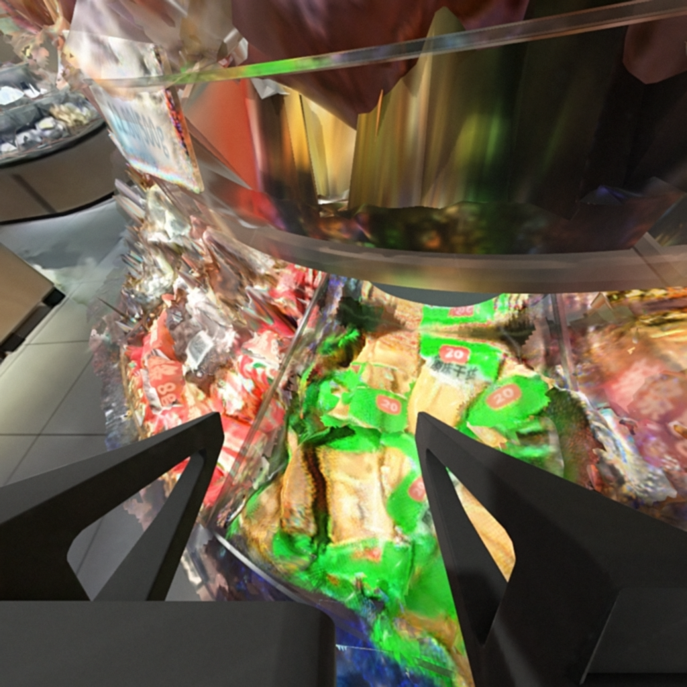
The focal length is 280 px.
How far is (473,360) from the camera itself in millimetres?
209

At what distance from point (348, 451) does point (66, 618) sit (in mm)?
218

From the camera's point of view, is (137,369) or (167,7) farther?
(137,369)

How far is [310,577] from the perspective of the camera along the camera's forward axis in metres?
0.203

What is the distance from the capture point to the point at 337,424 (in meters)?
0.219

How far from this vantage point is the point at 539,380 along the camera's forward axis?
0.185m

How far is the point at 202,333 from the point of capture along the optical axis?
26.7cm

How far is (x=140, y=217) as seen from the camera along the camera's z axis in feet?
1.024

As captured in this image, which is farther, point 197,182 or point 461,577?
point 197,182

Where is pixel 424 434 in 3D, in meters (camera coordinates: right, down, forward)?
(0.030, 0.033, 0.101)

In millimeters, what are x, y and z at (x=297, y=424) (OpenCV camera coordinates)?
(-40, 71, 242)

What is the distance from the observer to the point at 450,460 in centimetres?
7.9

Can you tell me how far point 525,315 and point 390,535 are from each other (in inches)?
7.63

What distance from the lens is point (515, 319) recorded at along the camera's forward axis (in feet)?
0.705

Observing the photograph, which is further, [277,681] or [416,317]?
[416,317]

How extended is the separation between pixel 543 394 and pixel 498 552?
0.117m

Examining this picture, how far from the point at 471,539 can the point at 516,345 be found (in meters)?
0.173

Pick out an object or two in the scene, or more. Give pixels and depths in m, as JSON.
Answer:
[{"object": "green packet", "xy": [371, 415], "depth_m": 0.220}, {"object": "snack packet", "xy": [195, 341], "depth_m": 0.265}, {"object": "price tag", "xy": [175, 151], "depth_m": 0.121}, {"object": "loose packet", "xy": [266, 342], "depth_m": 0.250}]
